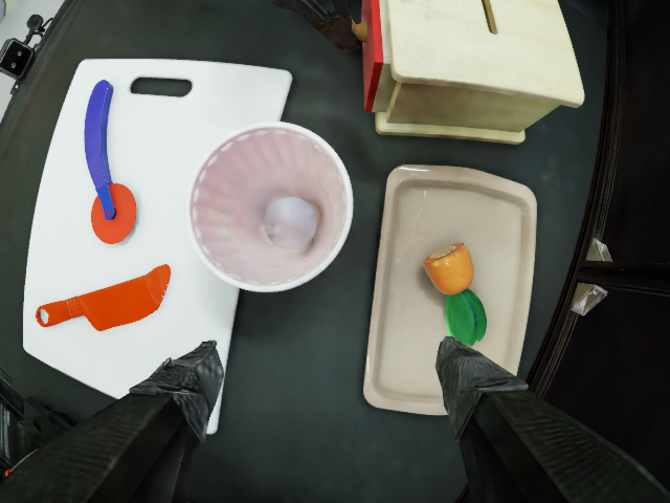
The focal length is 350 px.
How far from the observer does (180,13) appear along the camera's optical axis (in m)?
0.304

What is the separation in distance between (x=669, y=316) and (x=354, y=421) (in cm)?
29.3

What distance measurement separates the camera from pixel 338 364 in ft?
0.996

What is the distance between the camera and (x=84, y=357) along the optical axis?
11.67 inches

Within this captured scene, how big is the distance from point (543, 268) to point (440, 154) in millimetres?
154

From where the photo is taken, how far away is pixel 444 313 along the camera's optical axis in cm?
30.0

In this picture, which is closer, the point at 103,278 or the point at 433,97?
the point at 433,97

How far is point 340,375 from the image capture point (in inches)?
11.95

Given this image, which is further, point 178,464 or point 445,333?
point 445,333

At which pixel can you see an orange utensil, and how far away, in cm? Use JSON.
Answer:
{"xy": [136, 303], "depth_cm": 29.2}

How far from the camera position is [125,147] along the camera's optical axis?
297 mm

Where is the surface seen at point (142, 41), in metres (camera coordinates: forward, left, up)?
(0.304, 0.219, 0.240)

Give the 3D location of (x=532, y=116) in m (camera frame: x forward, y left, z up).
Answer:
(0.250, -0.169, 0.115)

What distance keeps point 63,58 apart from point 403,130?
438 millimetres

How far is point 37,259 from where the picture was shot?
29.7 centimetres

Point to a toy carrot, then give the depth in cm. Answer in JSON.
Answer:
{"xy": [454, 281], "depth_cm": 26.6}

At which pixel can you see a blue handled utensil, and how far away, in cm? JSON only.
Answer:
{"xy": [113, 202], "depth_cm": 28.8}

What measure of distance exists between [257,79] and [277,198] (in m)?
0.120

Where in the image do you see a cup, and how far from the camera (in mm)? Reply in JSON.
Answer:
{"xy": [284, 220], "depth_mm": 301}

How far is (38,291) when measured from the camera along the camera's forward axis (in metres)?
0.297

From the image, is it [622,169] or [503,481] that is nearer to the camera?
[503,481]
